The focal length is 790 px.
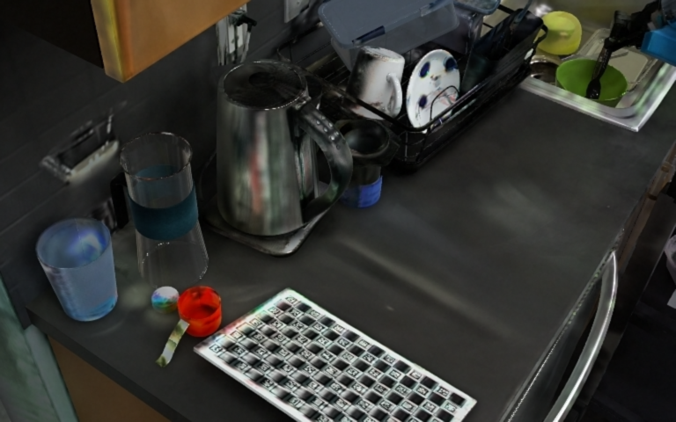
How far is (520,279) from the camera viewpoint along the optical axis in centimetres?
114.6

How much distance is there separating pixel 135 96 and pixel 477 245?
54.1 cm

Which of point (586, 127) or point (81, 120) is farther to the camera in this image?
point (586, 127)

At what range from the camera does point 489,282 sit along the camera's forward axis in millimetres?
1139

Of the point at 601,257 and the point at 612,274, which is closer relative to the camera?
the point at 601,257

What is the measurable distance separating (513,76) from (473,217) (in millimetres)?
381

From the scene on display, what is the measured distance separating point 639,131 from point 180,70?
80.4cm

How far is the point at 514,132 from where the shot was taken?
1385mm

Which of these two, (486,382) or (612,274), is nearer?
(486,382)

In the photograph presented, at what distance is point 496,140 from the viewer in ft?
4.49

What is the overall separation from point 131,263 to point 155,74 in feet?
0.89

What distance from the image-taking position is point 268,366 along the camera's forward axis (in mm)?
961

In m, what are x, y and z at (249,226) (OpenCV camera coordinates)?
(-0.128, 0.022, 1.145)

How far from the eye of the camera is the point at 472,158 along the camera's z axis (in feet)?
4.37

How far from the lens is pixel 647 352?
1.93 meters

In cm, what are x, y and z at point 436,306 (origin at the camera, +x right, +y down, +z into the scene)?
(13.7, 13.3, 110.5)

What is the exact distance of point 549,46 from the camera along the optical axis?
1.79m

